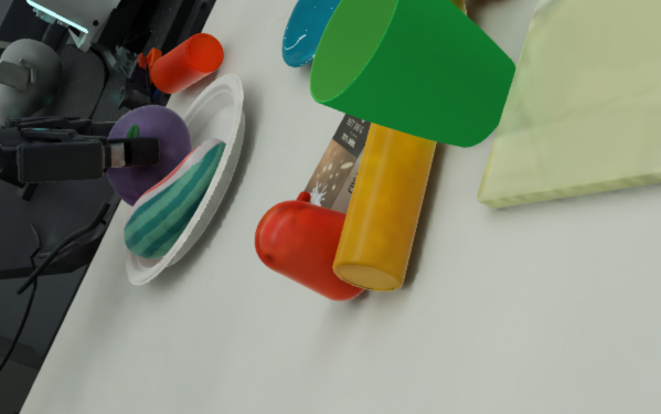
Estimate the camera's range to pixel (61,0). Measure in mm.
=> 1343 mm, roughly.
Estimate the camera's range to the green cup located at (432,88). Measure in mm.
=> 536 mm, roughly.
Estimate the camera's range to the pale yellow rectangular slab located at (577,70). Measure in mm.
=> 506 mm, roughly.
Estimate the camera's range to the yellow-orange bottle located at (388,219). Measure in mm.
=> 573 mm, roughly.
